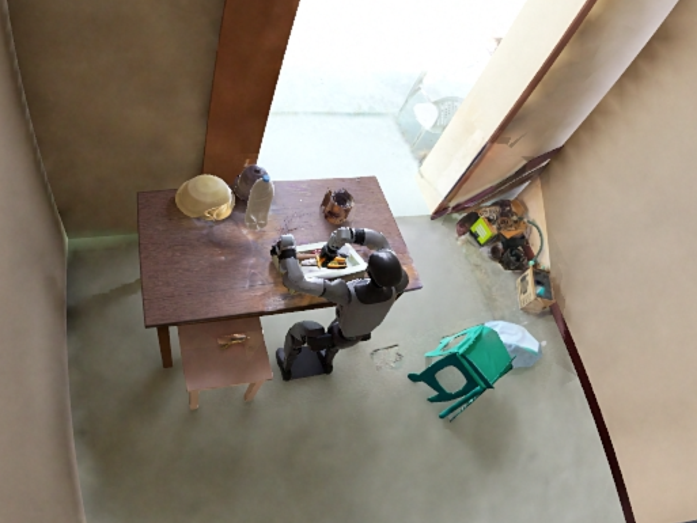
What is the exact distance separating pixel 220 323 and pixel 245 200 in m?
0.591

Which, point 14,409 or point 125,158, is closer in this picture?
point 14,409

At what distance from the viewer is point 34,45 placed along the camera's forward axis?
1.298 metres

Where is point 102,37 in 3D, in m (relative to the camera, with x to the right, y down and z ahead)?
(-0.971, -0.890, 1.409)

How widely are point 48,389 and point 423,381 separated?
2116 mm

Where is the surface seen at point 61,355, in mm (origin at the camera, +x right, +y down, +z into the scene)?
(-1517, 523, 1982)

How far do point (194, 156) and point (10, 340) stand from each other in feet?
4.429

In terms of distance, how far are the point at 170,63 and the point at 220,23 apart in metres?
0.285

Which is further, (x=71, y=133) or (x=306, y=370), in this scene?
(x=306, y=370)

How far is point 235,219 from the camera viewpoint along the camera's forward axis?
2009 millimetres

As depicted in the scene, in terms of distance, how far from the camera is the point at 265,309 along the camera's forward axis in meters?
1.836

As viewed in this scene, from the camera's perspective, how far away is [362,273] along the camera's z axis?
6.705ft

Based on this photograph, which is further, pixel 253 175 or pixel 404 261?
pixel 404 261

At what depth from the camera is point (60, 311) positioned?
207.8cm

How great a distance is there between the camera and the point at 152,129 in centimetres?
194.2

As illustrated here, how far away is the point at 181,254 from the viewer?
182.6 cm

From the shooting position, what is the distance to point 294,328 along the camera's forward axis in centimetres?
217.3
